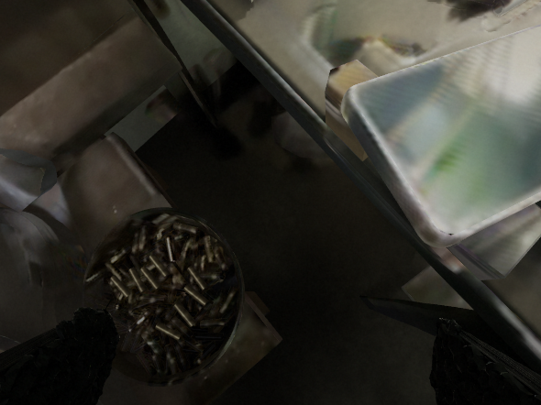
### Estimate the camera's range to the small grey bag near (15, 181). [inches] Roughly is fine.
Around 18 inches

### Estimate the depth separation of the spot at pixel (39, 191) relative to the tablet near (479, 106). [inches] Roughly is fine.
Around 13 inches

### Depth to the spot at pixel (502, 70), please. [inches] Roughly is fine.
Around 6 inches

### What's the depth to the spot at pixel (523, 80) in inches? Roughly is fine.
Around 6 inches

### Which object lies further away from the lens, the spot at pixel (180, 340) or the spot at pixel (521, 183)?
The spot at pixel (180, 340)

